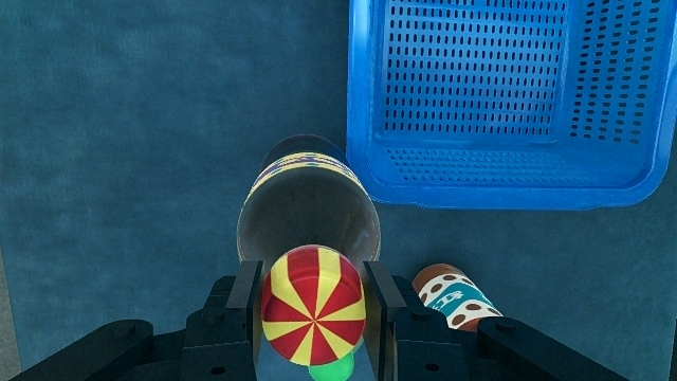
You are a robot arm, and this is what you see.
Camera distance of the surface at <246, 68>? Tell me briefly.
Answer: About 18.4 inches from the camera.
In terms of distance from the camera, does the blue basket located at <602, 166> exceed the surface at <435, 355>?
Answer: yep
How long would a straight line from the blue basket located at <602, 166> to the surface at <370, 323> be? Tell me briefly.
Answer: Estimated: 15.3 inches.
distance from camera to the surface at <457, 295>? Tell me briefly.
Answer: 17.2 inches or so.
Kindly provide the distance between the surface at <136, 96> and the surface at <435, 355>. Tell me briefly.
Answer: Roughly 17.4 inches in a straight line.
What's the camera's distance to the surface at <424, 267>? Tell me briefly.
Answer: Close to 20.6 inches.
